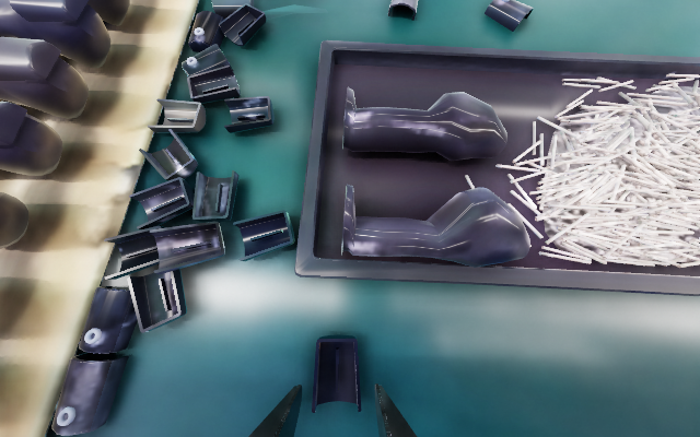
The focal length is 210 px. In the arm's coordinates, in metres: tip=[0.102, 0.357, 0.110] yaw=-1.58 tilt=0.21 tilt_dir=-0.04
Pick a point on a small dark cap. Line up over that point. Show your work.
Small dark cap: at (330, 380)
Spot straight below the gripper: (340, 368)
Error right in the image ≈ -0.004 m
Error up in the image ≈ -0.004 m
Image right, in the arm's axes = (cos(yaw), sin(yaw)) = (cos(-1.58), sin(-1.58)) = (-0.009, -1.000)
Image up, in the arm's axes = (-sin(yaw), cos(yaw)) = (1.000, -0.009)
Move = error right × image right + error up × image up = -0.004 × (-0.009, -1.000) + (-0.004) × (1.000, -0.009) = (-0.004, 0.004) m
New position = tip + move = (0.102, 0.357) + (-0.004, 0.004) = (0.098, 0.361) m
Distance to move = √((-0.004)² + 0.004²) = 0.006 m
Lined up to begin with (within 0.02 m)? 0.006 < 0.02, so yes
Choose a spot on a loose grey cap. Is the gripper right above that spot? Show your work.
Loose grey cap: at (190, 111)
Spot straight below the gripper: (340, 368)
Error right in the image ≈ -0.098 m
Error up in the image ≈ 0.145 m
Image right, in the arm's axes = (cos(yaw), sin(yaw)) = (cos(-1.58), sin(-1.58)) = (-0.009, -1.000)
Image up, in the arm's axes = (-sin(yaw), cos(yaw)) = (1.000, -0.009)
Move = error right × image right + error up × image up = -0.098 × (-0.009, -1.000) + 0.145 × (1.000, -0.009) = (0.146, 0.097) m
New position = tip + move = (0.102, 0.357) + (0.146, 0.097) = (0.248, 0.454) m
Distance to move = √(0.146² + 0.097²) = 0.175 m
Lined up (within 0.02 m)? 0.175 ≥ 0.02, so no
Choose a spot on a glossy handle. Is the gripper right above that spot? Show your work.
Glossy handle: at (42, 78)
Spot straight below the gripper: (340, 368)
Error right in the image ≈ -0.143 m
Error up in the image ≈ 0.134 m
Image right, in the arm's axes = (cos(yaw), sin(yaw)) = (cos(-1.58), sin(-1.58)) = (-0.009, -1.000)
Image up, in the arm's axes = (-sin(yaw), cos(yaw)) = (1.000, -0.009)
Move = error right × image right + error up × image up = -0.143 × (-0.009, -1.000) + 0.134 × (1.000, -0.009) = (0.135, 0.142) m
New position = tip + move = (0.102, 0.357) + (0.135, 0.142) = (0.237, 0.499) m
Distance to move = √(0.135² + 0.142²) = 0.196 m
Lined up (within 0.02 m)? 0.196 ≥ 0.02, so no
